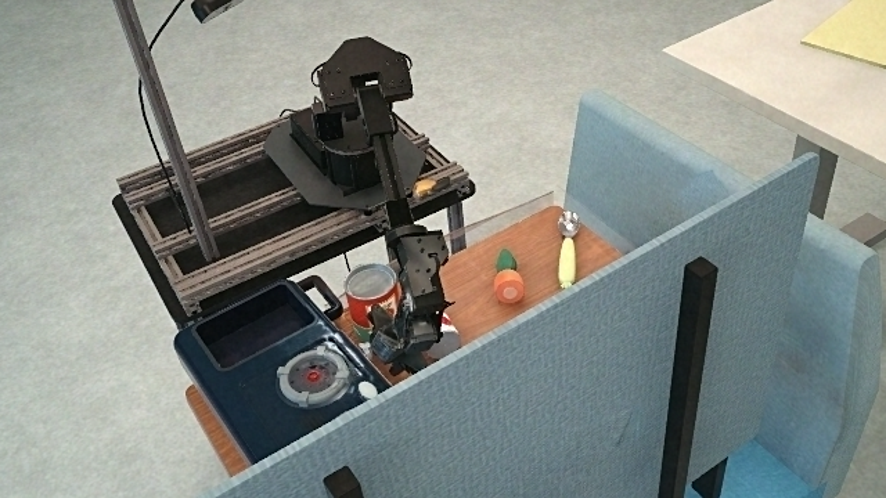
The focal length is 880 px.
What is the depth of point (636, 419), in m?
0.895
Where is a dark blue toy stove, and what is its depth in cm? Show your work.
Location: (263, 339)
Endpoints: (206, 403), (338, 329)
Apparent size = √((338 − 206)² + (403 − 329)²) = 151 px
Physical size ≈ 17.8 cm
Depth = focal length × physical size / apparent size = 880 × 17.8 / 151 = 103.7 cm
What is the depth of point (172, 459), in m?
1.876
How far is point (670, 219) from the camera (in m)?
1.280
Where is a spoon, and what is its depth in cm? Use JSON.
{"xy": [568, 223], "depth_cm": 125.9}
